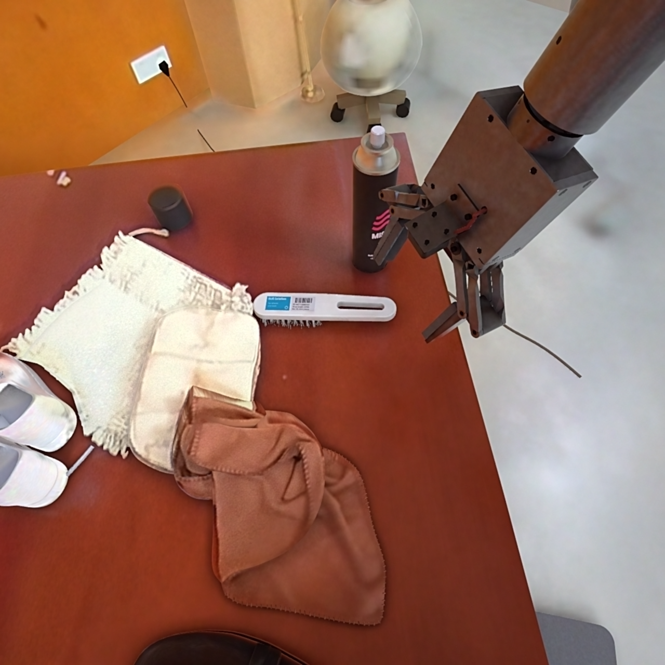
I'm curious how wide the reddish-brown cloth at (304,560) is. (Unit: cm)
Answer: 19.6 cm.
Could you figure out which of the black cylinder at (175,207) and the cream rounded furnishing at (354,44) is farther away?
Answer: The cream rounded furnishing.
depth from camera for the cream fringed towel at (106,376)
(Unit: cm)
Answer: 51.0 cm.
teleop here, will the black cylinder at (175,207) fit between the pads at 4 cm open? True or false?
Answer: False.
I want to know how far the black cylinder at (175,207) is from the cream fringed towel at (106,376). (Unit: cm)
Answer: 25.8 cm.
